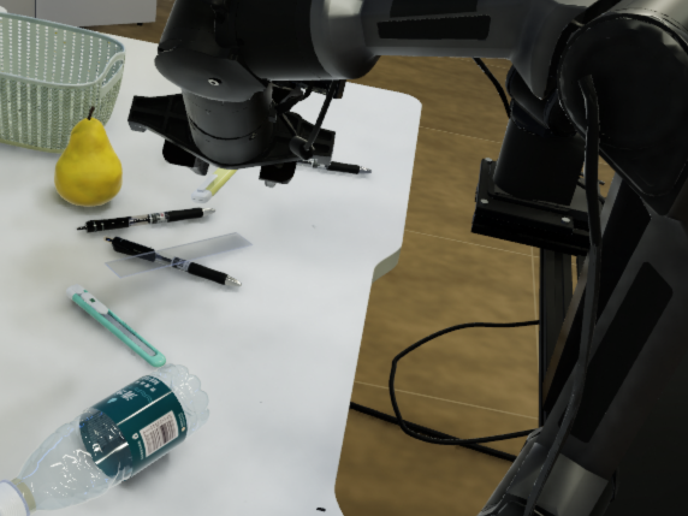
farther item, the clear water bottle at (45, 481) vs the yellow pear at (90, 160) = The yellow pear
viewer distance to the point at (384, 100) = 1.38 metres
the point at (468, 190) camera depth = 2.73 metres
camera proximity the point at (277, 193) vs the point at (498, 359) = The point at (277, 193)
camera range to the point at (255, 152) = 0.69 metres
